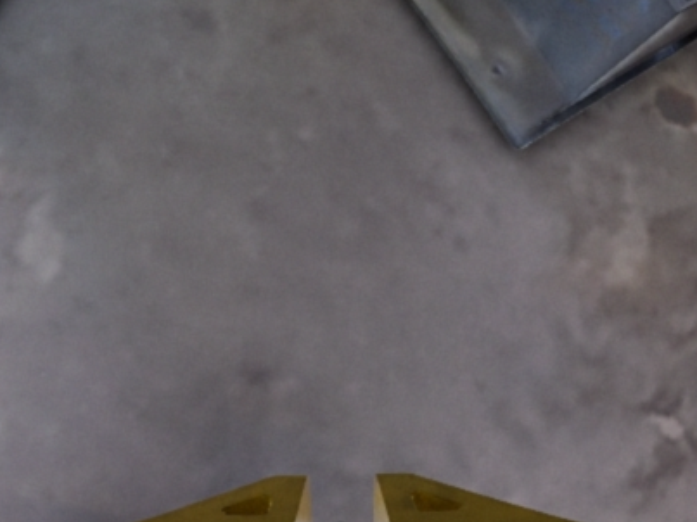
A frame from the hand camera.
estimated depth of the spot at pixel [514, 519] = 71 millimeters.
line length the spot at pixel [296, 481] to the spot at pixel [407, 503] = 16 millimeters.
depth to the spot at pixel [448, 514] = 73 millimeters.
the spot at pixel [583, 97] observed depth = 302 millimeters.
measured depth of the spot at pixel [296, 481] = 84 millimeters.
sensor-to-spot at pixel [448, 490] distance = 80 millimeters.
